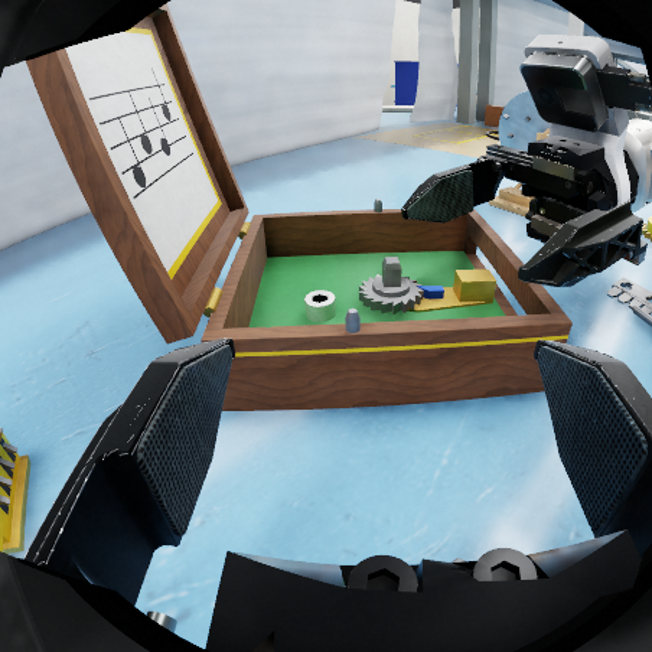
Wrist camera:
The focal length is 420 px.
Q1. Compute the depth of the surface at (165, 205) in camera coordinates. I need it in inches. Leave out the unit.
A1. 7.5

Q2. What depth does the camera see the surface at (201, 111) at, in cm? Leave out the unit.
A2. 24.4

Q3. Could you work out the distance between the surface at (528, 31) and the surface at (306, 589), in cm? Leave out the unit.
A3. 150.8

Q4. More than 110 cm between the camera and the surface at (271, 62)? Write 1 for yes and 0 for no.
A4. 0

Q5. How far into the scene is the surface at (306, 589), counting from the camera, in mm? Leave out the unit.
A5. 27

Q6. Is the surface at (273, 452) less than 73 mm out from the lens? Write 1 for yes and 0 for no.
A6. 0

